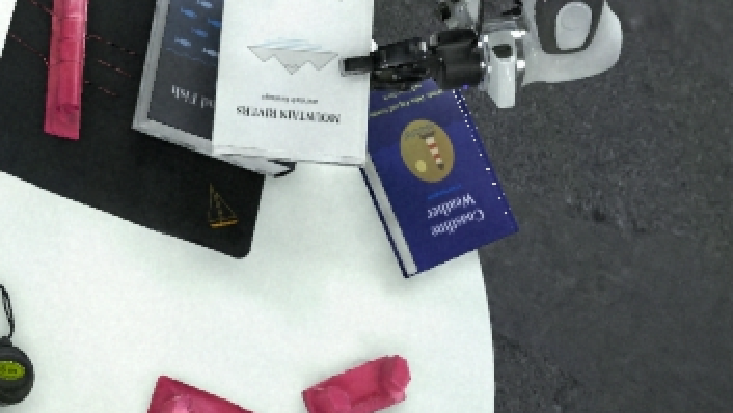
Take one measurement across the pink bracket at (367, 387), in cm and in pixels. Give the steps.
True span ≈ 13.8 cm
Opposite edges: (308, 412), (408, 371)
Apparent span = √((408 - 308)² + (412 - 371)²) = 108 px
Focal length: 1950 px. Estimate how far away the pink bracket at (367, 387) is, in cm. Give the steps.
Distance = focal length · true span / apparent span = 1950 · 13.8 / 108 = 249.2 cm
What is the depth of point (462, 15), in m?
2.427
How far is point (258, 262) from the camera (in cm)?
242.3
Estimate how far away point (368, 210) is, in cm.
253.4
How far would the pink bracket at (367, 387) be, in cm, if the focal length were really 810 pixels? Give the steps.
Distance = focal length · true span / apparent span = 810 · 13.8 / 108 = 103.5 cm
